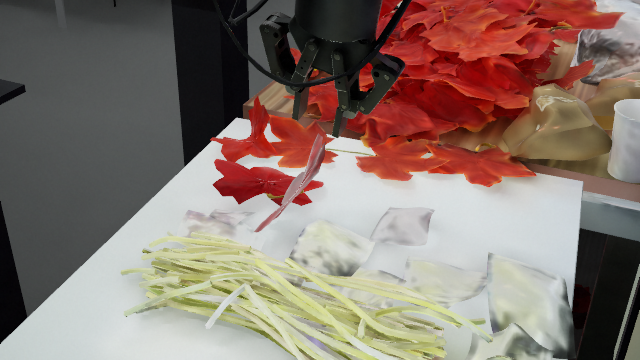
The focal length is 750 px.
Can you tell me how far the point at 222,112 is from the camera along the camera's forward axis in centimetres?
185.7

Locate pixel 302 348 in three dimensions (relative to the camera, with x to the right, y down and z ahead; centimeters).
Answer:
(-1.5, 14.2, 63.0)

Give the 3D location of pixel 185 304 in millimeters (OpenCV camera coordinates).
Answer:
(-127, 118, 709)

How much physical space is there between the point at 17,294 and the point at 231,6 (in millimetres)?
830

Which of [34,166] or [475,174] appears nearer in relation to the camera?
[475,174]

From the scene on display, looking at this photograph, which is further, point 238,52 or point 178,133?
point 178,133

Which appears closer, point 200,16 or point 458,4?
point 458,4

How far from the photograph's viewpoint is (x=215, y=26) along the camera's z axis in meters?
1.747

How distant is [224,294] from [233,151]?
0.973 ft

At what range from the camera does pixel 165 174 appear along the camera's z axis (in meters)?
2.431

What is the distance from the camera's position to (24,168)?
2.446 metres

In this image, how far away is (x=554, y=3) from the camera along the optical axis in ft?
3.807

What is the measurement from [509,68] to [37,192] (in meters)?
1.715

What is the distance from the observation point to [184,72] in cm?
184.8

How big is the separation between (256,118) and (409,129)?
21.1cm

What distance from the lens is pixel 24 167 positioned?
8.042ft

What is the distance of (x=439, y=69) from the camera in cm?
111.2

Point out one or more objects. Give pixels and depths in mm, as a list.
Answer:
- maple leaf (491,168): 958 mm
- olive-beige bags (560,135): 939 mm
